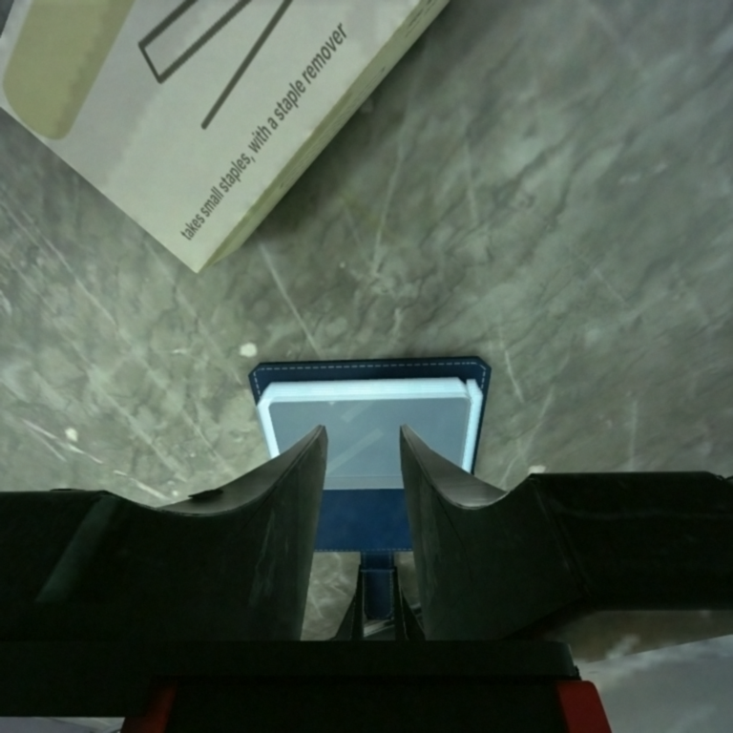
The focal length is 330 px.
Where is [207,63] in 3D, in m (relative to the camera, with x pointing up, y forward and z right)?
(0.064, 0.070, -0.033)

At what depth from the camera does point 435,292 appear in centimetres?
13.1

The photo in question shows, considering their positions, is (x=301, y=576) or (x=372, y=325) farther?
(x=372, y=325)

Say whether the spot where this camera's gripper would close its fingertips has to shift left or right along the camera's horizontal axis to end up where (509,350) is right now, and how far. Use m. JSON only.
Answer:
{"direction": "right", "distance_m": 0.063}

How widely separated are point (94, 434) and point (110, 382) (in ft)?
0.13

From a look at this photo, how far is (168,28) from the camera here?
2.66 inches

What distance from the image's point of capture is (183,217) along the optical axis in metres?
0.09

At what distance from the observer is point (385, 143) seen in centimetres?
10.6

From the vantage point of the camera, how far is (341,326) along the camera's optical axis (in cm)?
13.9

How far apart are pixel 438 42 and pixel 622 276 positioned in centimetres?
10.1

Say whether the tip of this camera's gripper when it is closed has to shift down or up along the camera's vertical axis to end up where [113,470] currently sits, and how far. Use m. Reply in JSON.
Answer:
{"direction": "down", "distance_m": 0.035}

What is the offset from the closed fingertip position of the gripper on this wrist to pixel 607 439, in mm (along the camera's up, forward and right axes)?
(-14, 28, 124)

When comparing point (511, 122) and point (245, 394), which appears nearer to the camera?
point (511, 122)

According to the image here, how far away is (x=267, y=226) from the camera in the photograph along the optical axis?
0.12 m

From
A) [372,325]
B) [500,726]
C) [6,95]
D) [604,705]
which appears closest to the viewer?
[500,726]

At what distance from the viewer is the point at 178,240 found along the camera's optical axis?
0.09 metres

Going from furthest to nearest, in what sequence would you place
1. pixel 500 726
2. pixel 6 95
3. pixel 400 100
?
pixel 400 100 > pixel 6 95 > pixel 500 726

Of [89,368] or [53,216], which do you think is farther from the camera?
[89,368]

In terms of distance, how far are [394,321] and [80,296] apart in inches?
4.97

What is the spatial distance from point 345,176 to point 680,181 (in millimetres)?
110

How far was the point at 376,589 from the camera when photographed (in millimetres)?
228

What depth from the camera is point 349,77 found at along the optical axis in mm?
71

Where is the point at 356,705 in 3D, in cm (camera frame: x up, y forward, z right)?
(-2.2, 2.2, -0.1)

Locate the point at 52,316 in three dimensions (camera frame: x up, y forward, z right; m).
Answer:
(0.021, 0.139, -0.130)

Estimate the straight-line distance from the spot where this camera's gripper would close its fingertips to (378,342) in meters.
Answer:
0.03

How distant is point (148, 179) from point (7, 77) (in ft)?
0.10

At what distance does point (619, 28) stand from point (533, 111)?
0.03 m
